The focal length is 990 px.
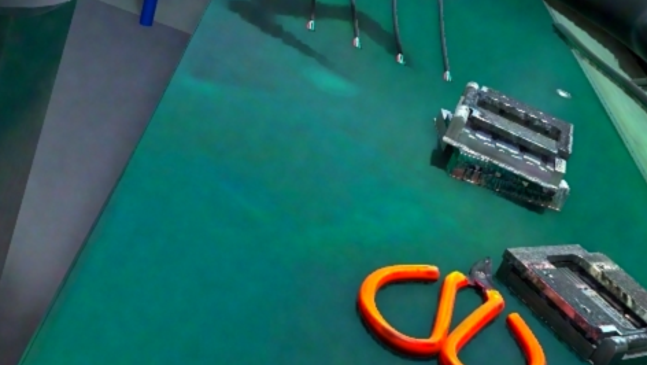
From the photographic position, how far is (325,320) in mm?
426

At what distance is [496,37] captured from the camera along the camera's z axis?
0.948 m

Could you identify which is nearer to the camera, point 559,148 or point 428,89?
point 559,148

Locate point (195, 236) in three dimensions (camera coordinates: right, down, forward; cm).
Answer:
(-5.8, 2.4, 44.4)

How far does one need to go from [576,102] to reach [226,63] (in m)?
0.351

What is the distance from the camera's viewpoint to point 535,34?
3.324 ft

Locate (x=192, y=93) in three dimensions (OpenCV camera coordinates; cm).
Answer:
(-7.7, -5.2, 57.8)

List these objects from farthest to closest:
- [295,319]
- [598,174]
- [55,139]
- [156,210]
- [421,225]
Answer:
[55,139] → [598,174] → [421,225] → [156,210] → [295,319]

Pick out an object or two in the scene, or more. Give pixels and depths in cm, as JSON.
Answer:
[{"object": "orange handled scissors", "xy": [420, 273], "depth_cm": 48.0}]

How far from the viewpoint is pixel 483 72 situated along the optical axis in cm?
83.3

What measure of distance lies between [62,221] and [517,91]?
1175mm

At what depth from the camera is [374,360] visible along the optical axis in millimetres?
414

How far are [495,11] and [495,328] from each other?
0.625 meters

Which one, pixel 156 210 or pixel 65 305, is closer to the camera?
pixel 65 305

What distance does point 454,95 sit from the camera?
75.2 cm

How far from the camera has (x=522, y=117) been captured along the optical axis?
26.00 inches

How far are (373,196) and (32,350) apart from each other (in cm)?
24.9

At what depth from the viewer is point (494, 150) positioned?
609 mm
